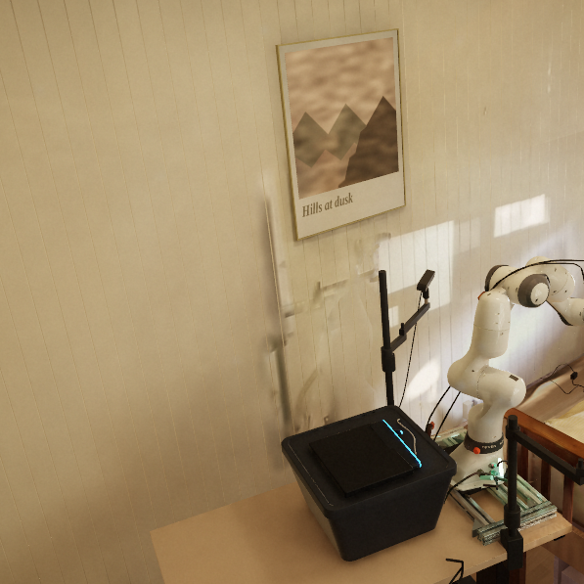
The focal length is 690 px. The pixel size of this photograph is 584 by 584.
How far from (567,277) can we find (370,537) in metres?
1.02

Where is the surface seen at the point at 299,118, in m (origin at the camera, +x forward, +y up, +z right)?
(2.793, 0.706, 0.032)

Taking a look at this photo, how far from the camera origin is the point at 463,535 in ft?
7.00

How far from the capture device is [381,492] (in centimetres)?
198.5

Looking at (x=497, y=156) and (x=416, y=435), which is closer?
(x=416, y=435)

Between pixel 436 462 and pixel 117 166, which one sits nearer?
pixel 436 462

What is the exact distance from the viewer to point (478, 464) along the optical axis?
224.7 centimetres

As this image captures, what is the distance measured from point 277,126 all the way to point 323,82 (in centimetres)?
27.8

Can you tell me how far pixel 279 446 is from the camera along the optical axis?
3215mm

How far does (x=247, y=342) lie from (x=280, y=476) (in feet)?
2.44

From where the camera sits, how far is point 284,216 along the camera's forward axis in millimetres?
2890

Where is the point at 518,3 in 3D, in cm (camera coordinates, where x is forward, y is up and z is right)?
(336.8, 142.7, 112.2)

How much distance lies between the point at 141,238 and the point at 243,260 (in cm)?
46.1

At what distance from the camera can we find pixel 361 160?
9.966ft

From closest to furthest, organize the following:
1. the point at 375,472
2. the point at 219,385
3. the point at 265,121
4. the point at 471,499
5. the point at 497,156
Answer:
1. the point at 375,472
2. the point at 471,499
3. the point at 265,121
4. the point at 219,385
5. the point at 497,156

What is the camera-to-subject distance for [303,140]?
9.289 feet

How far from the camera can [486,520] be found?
2143mm
